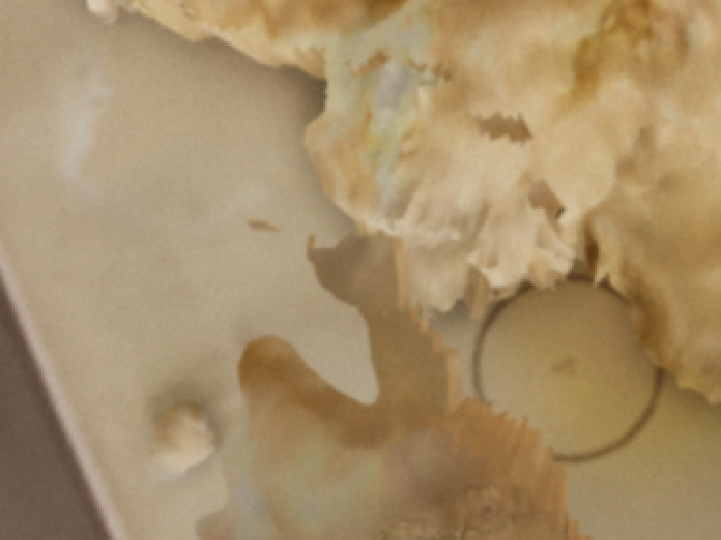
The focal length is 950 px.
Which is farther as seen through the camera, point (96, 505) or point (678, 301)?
point (96, 505)

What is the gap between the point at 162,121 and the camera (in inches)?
10.00

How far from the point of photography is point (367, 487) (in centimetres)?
9.3

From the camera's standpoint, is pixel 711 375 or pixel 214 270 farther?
pixel 214 270

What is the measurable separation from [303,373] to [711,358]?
0.372ft

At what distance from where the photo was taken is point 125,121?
0.844 ft

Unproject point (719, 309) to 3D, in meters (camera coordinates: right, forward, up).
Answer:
(0.077, 0.198, -0.008)

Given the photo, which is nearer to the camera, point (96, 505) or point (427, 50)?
point (427, 50)

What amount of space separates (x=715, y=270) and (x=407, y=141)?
0.237ft

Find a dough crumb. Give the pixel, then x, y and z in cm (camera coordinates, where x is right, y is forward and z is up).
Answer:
[175,450], at (-4.7, 24.2, -4.6)

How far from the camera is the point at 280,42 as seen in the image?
0.22 metres

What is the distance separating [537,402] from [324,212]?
0.07 metres

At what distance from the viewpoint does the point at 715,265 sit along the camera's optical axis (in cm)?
19.7

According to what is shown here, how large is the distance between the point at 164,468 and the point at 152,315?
0.04m

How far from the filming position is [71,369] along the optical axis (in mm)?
259

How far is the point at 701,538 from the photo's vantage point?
0.678ft

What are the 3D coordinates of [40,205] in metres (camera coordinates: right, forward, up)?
(-0.085, 0.264, 0.017)

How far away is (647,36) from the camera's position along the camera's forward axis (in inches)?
7.04
